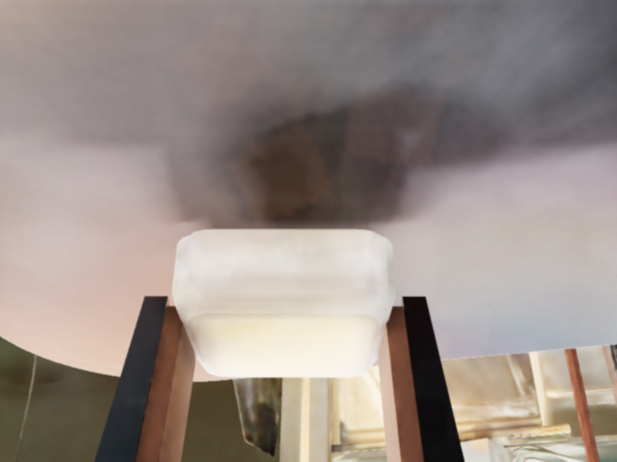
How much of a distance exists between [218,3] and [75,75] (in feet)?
0.084

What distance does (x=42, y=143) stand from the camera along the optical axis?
11.2 cm

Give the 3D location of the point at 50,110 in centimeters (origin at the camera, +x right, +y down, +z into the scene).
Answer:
(-4.0, -1.9, 10.5)

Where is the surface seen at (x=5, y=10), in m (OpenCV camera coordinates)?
(-0.039, -0.029, 0.088)

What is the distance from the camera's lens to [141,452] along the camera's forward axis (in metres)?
0.090

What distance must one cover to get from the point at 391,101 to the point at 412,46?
0.44 inches

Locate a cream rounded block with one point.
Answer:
[302, 297]

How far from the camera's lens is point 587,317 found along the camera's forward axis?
17.0cm

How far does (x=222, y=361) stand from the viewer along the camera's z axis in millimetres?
115

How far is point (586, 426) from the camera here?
58.4 cm

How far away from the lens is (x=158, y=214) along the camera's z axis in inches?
5.11

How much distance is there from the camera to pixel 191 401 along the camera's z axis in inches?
53.00

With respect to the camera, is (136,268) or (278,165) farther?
(136,268)

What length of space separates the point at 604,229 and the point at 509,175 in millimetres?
30

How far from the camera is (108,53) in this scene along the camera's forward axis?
0.310 feet

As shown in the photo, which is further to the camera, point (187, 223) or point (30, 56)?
point (187, 223)

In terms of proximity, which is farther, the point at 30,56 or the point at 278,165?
the point at 278,165

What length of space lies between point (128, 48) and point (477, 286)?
9.7cm
